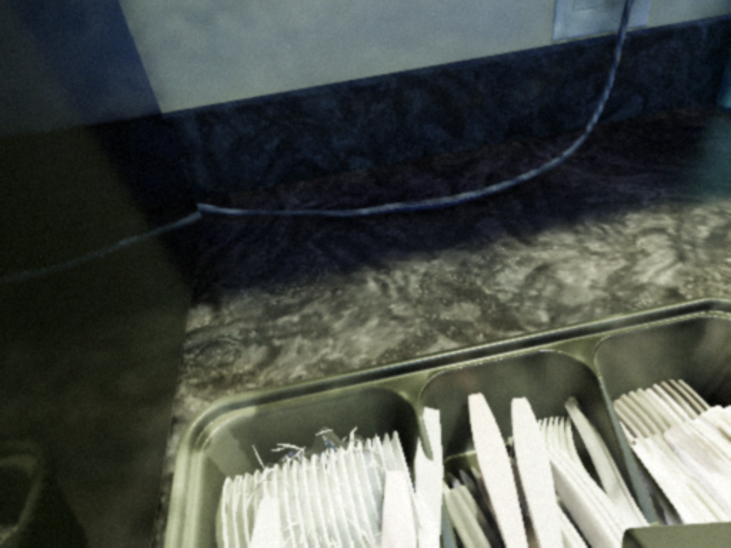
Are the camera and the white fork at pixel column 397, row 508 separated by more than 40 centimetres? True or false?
false
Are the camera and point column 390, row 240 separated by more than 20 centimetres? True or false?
true
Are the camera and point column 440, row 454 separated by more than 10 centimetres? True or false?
true
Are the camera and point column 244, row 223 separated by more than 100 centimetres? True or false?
false
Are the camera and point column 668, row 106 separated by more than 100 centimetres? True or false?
false
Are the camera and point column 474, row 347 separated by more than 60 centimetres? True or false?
false
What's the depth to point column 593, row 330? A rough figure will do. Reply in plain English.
The distance between the lens and point column 593, row 330 is 26 centimetres.
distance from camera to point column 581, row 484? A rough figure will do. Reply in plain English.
From the lens, point column 581, row 484 is about 22 centimetres away.
